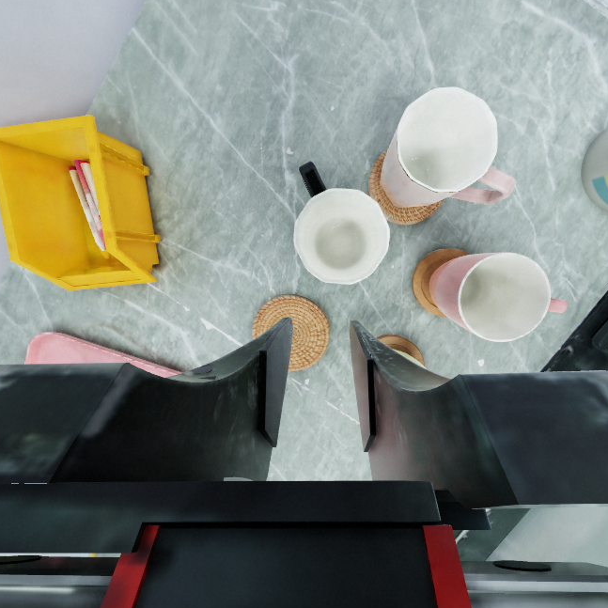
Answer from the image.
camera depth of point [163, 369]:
14.8 inches.
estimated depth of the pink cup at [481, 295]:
11.3 inches.
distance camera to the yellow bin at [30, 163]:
12.0 inches.
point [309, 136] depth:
11.8 inches.
